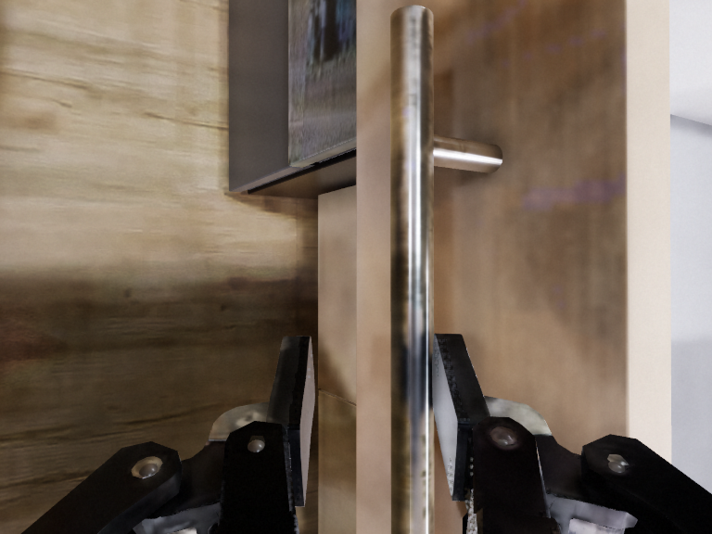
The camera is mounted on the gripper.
The spot at (52, 298) lies at roughly 78.1 centimetres from the camera.
Of the spot at (93, 157) and the spot at (566, 272), the one farther from the camera is the spot at (93, 157).
The camera sees the spot at (570, 468) at a depth of 9.9 centimetres.
The spot at (15, 181) sits 75.9 centimetres from the camera.
Looking through the camera, the spot at (183, 383) is about 87.7 centimetres away.
Seen from the camera, the spot at (421, 488) lies at a depth of 14.2 centimetres.
The segment joining the spot at (183, 383) and the spot at (421, 488) has a length of 80.5 centimetres.
